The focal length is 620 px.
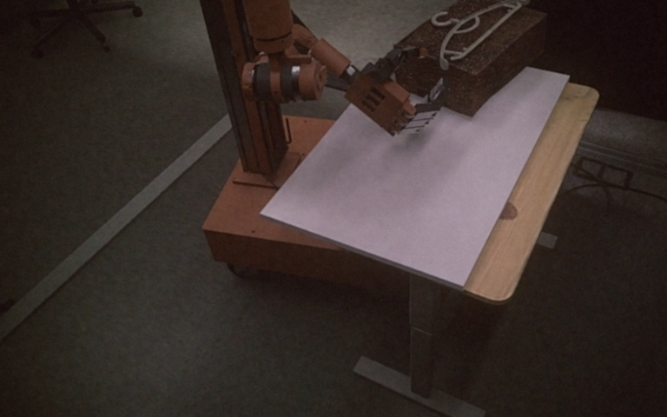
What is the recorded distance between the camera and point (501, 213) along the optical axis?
1392 mm

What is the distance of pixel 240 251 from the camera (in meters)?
1.917

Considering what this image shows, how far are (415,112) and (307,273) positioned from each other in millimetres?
692

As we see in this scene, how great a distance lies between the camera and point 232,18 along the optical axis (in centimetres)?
156.9

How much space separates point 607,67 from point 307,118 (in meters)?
1.246

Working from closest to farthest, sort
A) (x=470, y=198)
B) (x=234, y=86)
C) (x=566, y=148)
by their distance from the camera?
1. (x=470, y=198)
2. (x=566, y=148)
3. (x=234, y=86)

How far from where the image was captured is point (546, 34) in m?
2.511

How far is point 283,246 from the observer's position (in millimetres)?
1837

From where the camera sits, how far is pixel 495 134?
156.2 cm

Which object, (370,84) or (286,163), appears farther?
(286,163)

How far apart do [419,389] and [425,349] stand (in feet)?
0.727

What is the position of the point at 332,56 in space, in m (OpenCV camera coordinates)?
(-0.003, -0.351, 1.430)

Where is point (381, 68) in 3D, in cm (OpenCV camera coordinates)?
(10.7, -31.1, 136.8)

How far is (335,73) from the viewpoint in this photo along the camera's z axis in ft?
4.739

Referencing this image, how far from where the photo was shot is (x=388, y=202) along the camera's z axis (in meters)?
1.428

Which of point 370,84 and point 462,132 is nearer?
point 370,84

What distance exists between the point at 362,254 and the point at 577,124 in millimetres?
689

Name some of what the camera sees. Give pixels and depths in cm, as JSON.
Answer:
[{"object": "plastic clothes hanger", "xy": [514, 5], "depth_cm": 175.0}]
